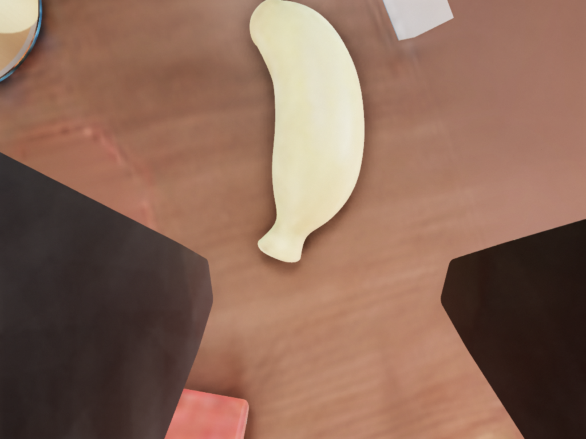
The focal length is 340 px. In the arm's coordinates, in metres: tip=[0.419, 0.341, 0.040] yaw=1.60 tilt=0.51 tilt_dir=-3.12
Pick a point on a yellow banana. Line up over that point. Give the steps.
Yellow banana: pixel (316, 192)
Where the gripper would land: (312, 256)
Gap right in the picture ≈ 0.001 m
Gap up in the picture ≈ 0.023 m
Picture right, in the arm's axes = (cos(yaw), sin(yaw)) = (cos(1.60), sin(1.60)) = (-0.029, 1.000)
Picture up, in the arm's axes = (-sin(yaw), cos(yaw)) = (-1.000, -0.029)
Move = gap right × picture right + gap up × picture up = 0.001 × (-0.029, 1.000) + 0.023 × (-1.000, -0.029) = (-0.023, 0.000) m
New position = tip + move = (0.419, 0.341) + (-0.023, 0.000) = (0.396, 0.341) m
Distance to move = √((-0.023)² + 0.000²) = 0.023 m
Already lined up (within 0.02 m)? 0.023 ≥ 0.02, so no
